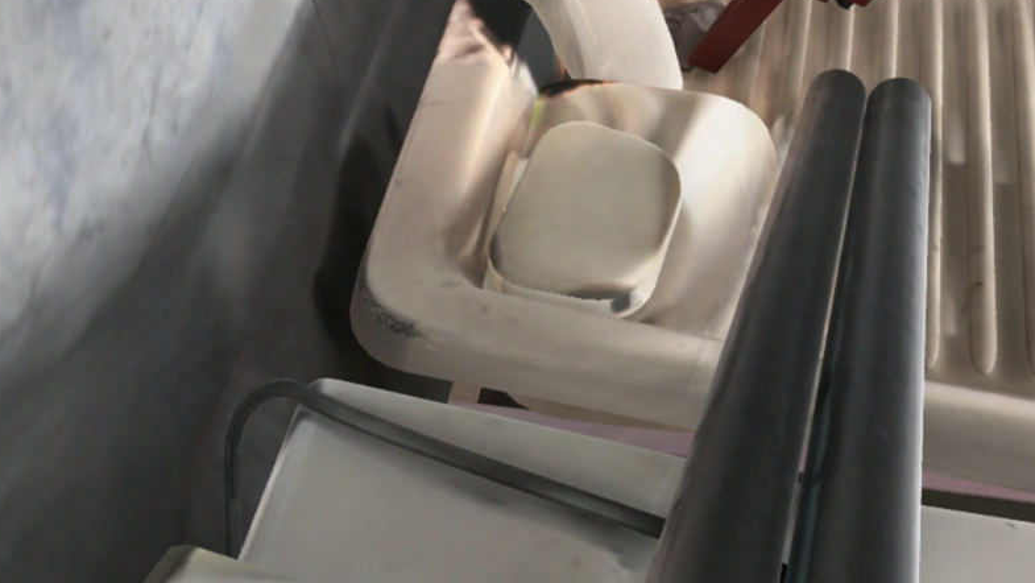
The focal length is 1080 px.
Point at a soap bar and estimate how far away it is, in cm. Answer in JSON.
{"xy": [613, 242], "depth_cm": 44.6}
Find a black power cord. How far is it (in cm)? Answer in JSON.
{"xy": [234, 505], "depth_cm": 40.3}
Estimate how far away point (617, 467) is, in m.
0.336
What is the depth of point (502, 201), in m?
0.485
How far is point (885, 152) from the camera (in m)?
0.492
